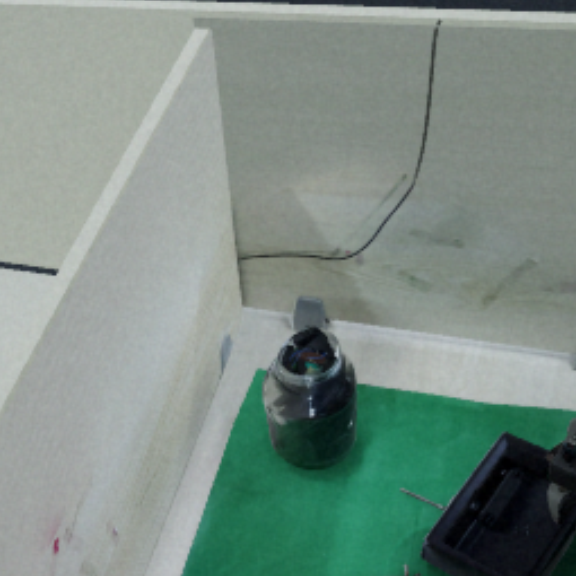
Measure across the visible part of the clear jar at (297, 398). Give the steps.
Physical size ≈ 10.8 cm
Opposite edges: (262, 398), (356, 398)
Size in pixels = 356 − 262 = 94 px
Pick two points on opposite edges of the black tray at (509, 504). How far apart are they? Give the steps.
Physical size ≈ 12.4 cm
Opposite edges: (461, 487), (562, 555)
Size in pixels = √((562 − 461)² + (555 − 487)²) = 122 px
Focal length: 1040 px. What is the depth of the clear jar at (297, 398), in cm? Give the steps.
Distance from the camera = focal length × physical size ÷ size in pixels = 1040 × 10.8 ÷ 94 = 119.5 cm
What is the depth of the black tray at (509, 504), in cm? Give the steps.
Distance from the camera = focal length × physical size ÷ size in pixels = 1040 × 12.4 ÷ 122 = 105.7 cm
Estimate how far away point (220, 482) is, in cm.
127.3
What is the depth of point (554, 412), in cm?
125.6
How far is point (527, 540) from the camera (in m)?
1.131
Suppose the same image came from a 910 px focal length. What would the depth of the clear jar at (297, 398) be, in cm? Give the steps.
Distance from the camera = focal length × physical size ÷ size in pixels = 910 × 10.8 ÷ 94 = 104.6 cm
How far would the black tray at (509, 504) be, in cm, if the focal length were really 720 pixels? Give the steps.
Distance from the camera = focal length × physical size ÷ size in pixels = 720 × 12.4 ÷ 122 = 73.2 cm
